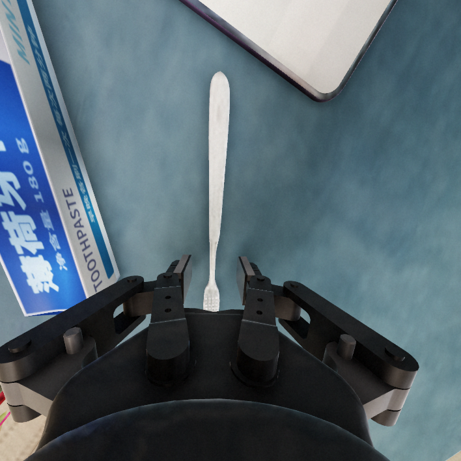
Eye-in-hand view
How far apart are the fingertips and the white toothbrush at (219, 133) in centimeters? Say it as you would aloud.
ten centimetres
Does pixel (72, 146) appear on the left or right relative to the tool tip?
left
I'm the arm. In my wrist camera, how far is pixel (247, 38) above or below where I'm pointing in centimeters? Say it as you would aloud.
up by sixteen centimetres
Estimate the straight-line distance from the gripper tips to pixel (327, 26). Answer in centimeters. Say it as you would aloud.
eighteen centimetres
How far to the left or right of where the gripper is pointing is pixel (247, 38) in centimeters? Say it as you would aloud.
right by two centimetres
